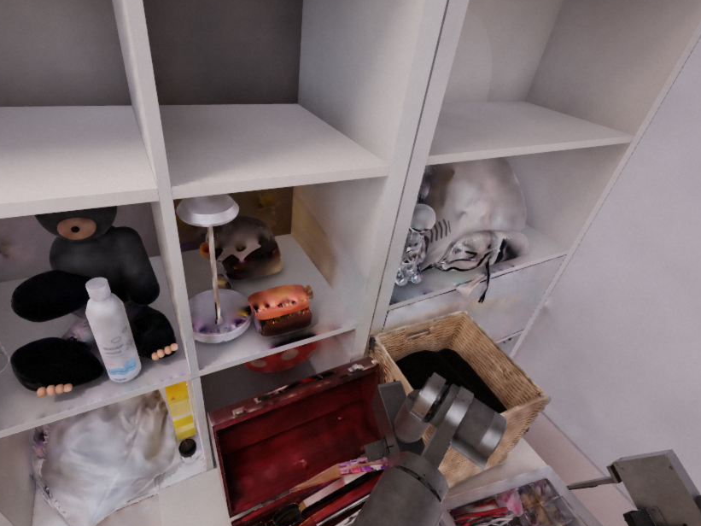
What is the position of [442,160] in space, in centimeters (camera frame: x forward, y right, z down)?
(70.4, 17.0, -19.1)

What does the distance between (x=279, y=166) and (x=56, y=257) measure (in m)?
0.408

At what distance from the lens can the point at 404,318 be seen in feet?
3.130

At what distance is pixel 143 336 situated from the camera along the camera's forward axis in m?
0.635

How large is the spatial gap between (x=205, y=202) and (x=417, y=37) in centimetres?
38.5

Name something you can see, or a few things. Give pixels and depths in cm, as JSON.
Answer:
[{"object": "lotion bottle", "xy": [114, 355], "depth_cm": 57.9}, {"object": "white desk lamp", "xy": [210, 312], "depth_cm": 74.7}, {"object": "purple patterned slab", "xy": [341, 471], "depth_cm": 73.2}]

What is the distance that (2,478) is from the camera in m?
0.645

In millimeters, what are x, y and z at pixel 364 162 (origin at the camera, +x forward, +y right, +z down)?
(611, 21, -164)

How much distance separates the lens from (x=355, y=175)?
592 mm

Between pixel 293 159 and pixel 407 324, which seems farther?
pixel 407 324

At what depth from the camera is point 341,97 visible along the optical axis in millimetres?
702

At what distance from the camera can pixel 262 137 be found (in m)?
0.652

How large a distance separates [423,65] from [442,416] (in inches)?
18.73

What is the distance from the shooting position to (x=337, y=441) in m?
0.905

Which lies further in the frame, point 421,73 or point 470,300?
point 470,300

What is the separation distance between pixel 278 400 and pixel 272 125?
1.768 ft

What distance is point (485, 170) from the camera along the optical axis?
3.629 ft

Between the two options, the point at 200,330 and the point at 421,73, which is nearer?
the point at 421,73
